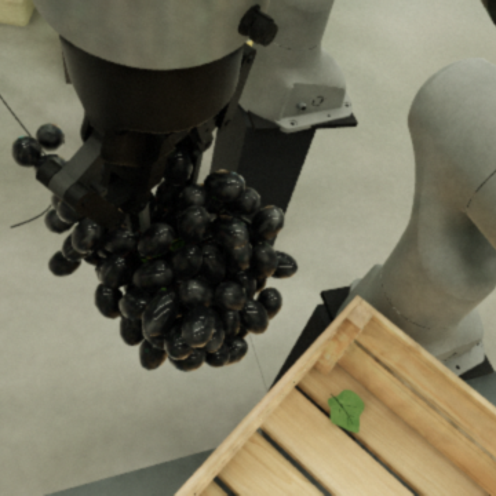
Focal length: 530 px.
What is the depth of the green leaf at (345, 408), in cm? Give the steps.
Real span ≈ 4.7 cm
Endpoints: (341, 427), (349, 390)
Apparent span = √((349 - 341)² + (427 - 390)²) = 38 px
Distance from the camera = focal length × real span / apparent span = 530 × 4.7 / 38 = 65.6 cm
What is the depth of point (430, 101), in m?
0.480
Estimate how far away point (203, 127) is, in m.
0.288
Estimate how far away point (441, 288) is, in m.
0.537
